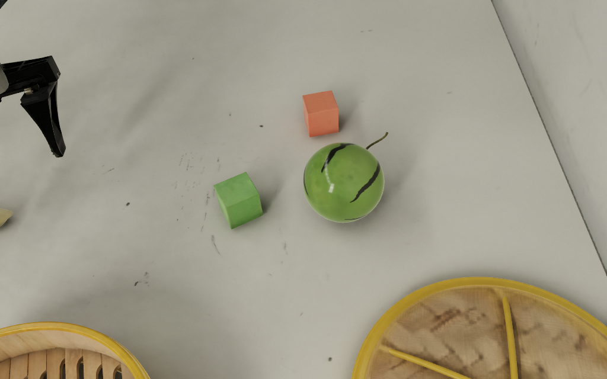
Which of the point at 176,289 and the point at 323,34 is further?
the point at 323,34

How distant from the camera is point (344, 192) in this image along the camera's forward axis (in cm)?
43.7

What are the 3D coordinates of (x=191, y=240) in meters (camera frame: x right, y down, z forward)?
(-0.109, 0.050, 0.489)

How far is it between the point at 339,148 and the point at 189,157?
20.0 centimetres

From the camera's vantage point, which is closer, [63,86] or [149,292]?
[149,292]

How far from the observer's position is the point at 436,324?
388 millimetres

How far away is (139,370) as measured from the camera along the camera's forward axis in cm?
33.7

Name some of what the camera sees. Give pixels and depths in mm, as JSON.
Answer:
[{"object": "green cube", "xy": [243, 211], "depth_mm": 485}, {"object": "green toy watermelon", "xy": [350, 189], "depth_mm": 437}, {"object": "orange cube", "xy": [325, 118], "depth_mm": 558}]

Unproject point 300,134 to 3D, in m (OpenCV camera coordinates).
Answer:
(-0.004, -0.064, 0.581)

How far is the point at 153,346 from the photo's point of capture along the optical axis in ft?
1.372

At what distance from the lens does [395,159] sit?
542 mm

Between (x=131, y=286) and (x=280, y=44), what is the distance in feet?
1.331

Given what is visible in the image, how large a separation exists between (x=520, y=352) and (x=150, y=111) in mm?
490

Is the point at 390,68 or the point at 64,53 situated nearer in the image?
the point at 390,68

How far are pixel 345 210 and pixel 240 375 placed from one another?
0.534 feet

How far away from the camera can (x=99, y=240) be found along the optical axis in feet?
1.633

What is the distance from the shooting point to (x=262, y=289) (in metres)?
0.447

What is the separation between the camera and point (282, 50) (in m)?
0.698
